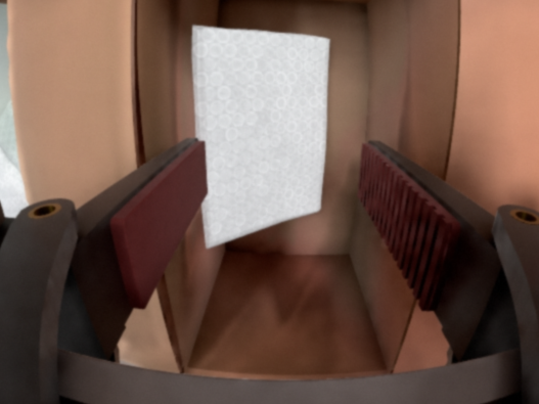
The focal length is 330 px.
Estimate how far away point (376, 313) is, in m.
0.17
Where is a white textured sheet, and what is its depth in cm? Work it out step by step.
Location: (276, 86)
Edges: (261, 30), (261, 229)
Apparent size = 229 − 30 = 199 px
True size ≈ 12.8 cm
Depth = focal length × true size / apparent size = 330 × 12.8 / 199 = 21.2 cm
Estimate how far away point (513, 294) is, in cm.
3.0
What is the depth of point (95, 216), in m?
0.05
